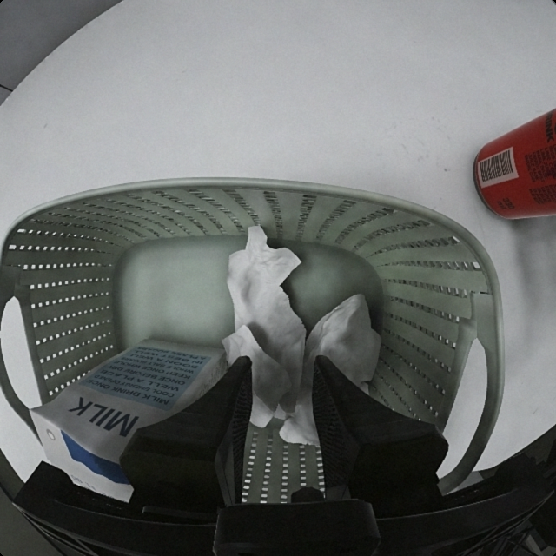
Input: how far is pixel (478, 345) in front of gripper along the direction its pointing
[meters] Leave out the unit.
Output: 0.036
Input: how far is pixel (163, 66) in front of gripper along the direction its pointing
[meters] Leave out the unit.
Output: 0.087
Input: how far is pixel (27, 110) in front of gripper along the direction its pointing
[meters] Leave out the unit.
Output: 0.107
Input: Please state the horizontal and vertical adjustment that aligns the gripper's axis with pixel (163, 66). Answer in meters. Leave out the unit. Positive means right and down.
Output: -0.091, -0.193
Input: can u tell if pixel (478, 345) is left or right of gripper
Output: right
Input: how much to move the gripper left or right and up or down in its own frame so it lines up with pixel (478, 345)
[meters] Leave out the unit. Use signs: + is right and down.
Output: 0.147, 0.017
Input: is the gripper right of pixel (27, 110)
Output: yes
